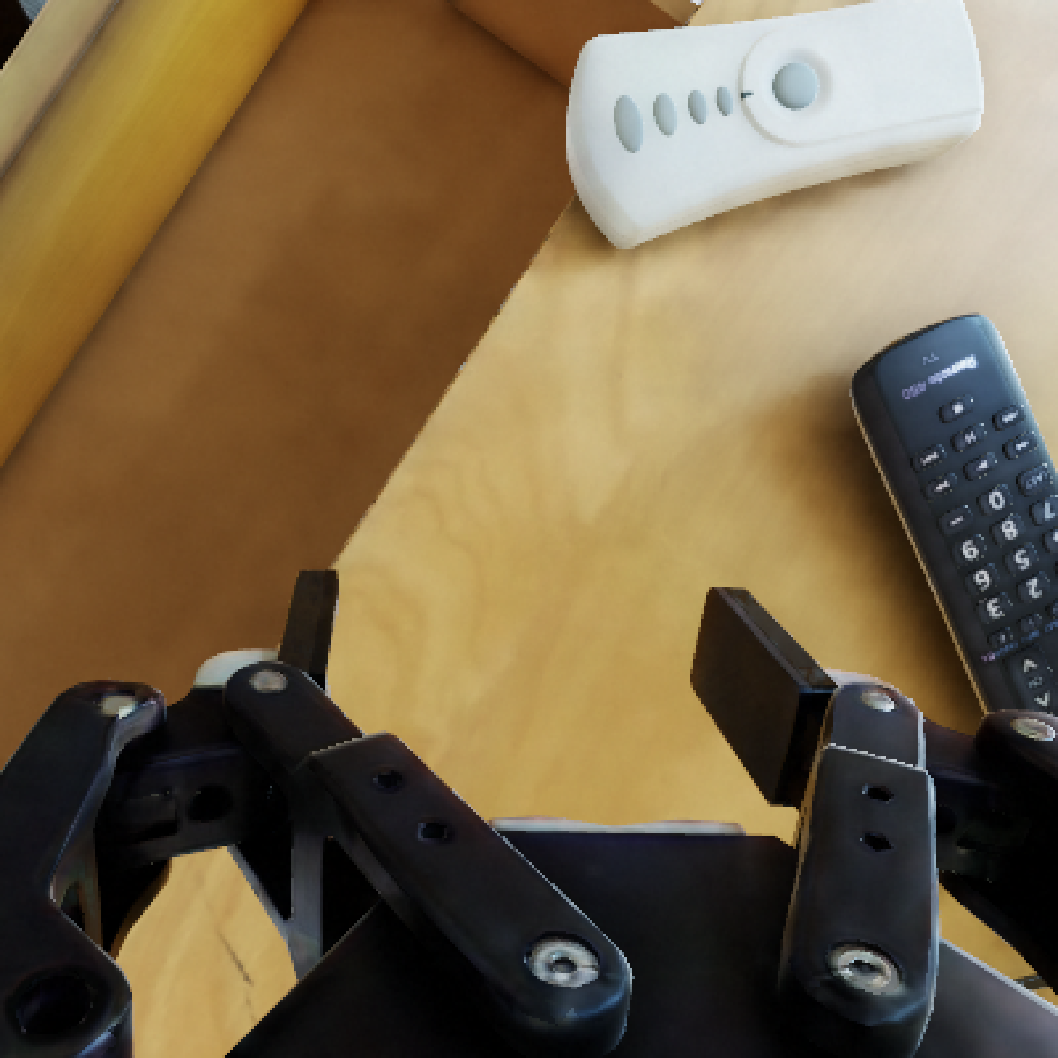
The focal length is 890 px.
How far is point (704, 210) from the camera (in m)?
0.28
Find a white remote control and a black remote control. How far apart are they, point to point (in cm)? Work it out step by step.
White remote control: at (845, 93), depth ≈ 26.8 cm
Black remote control: at (1022, 607), depth ≈ 28.5 cm
Offset across the image ≈ 17.0 cm
Depth offset = 28.5 - 26.8 = 1.7 cm
Distance = √(offset across the image² + depth offset²) = √(17.0² + 1.7²) = 17.1 cm
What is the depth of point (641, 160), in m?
0.27
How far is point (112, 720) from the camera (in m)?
0.10
